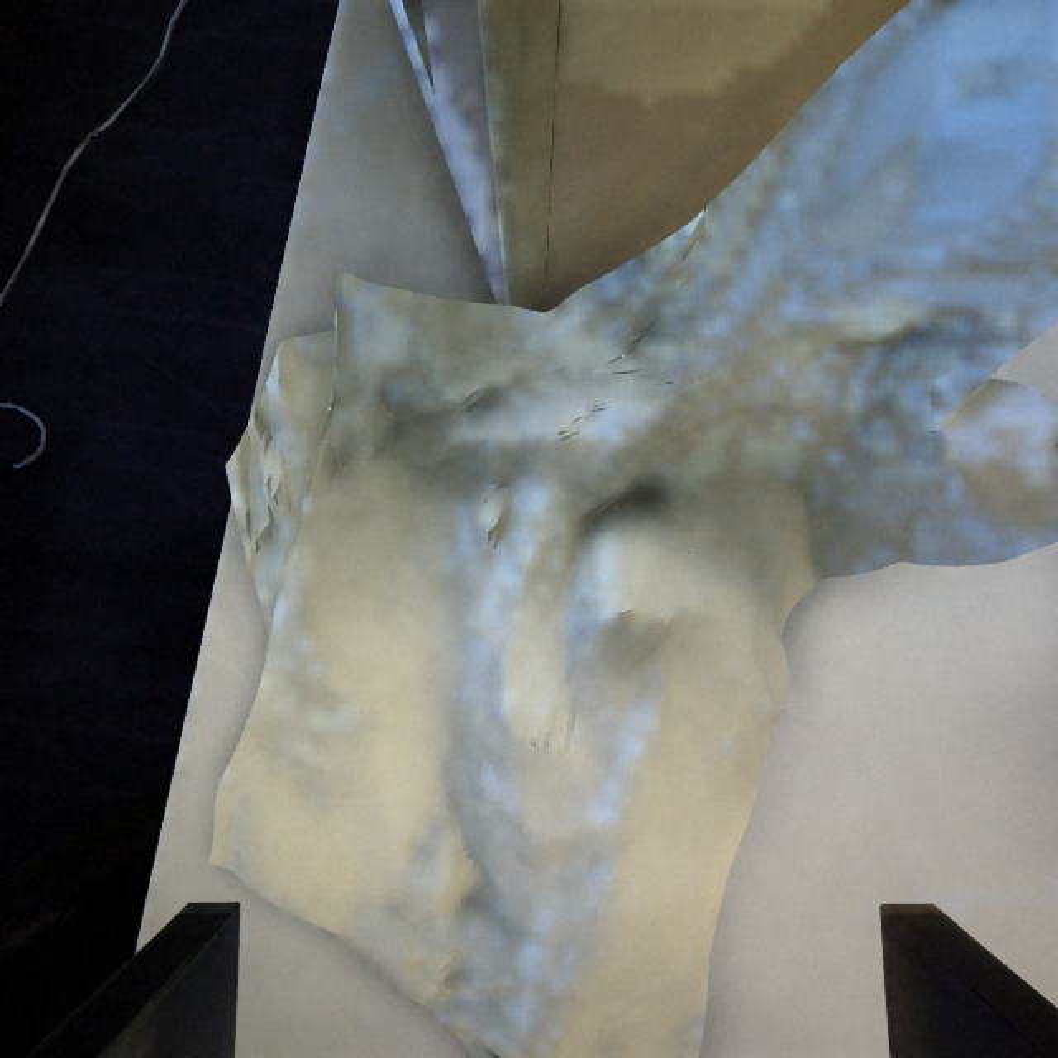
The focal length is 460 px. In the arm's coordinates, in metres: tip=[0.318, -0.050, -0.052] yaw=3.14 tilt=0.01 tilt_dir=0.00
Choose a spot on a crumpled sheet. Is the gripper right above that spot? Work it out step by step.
Crumpled sheet: at (551, 678)
Going straight down, the gripper lands at: (547, 839)
Gap right in the image ≈ 0.001 m
Gap up in the image ≈ 0.031 m
Image right, in the arm's axes = (cos(yaw), sin(yaw)) = (cos(3.14), sin(3.14)) = (-1.000, 0.002)
Image up, in the arm's axes = (-sin(yaw), cos(yaw)) = (-0.002, -1.000)
Move = gap right × image right + gap up × image up = 0.001 × (-1.000, 0.002) + 0.031 × (-0.002, -1.000) = (-0.001, -0.031) m
Goal = tip + move = (0.318, -0.050) + (-0.001, -0.031) = (0.317, -0.081) m
Length of the move = √((-0.001)² + (-0.031)²) = 0.031 m
Lined up (within 0.02 m)? 0.031 ≥ 0.02, so no
